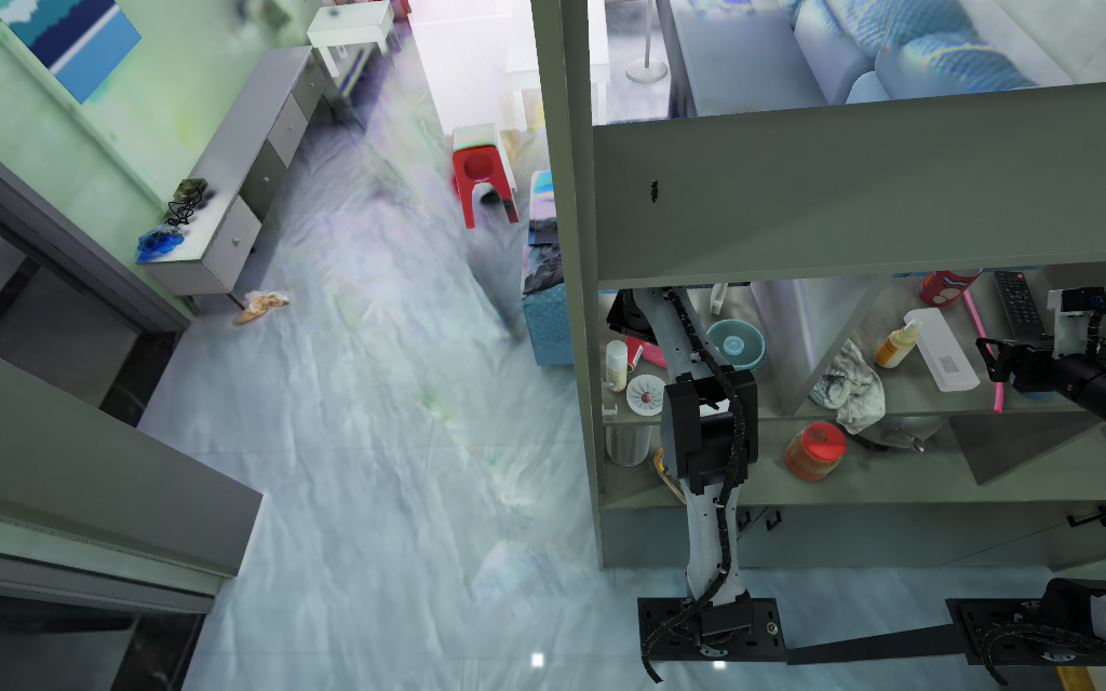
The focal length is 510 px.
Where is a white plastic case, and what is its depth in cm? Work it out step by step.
Location: (949, 374)
Edge pixels: (920, 309), (962, 390)
Size in the image = sqrt((962 - 920)^2 + (390 - 309)^2) = 91 px
Actual size: about 15.3 cm
Depth = focal length * actual size / size in the image = 510 * 15.3 / 91 = 85.7 cm
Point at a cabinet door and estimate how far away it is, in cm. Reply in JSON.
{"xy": [1056, 543], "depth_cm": 148.5}
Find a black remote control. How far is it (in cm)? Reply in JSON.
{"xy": [1019, 302], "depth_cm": 89.0}
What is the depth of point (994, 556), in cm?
164.8
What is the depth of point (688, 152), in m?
0.654
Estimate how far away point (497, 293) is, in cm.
273.5
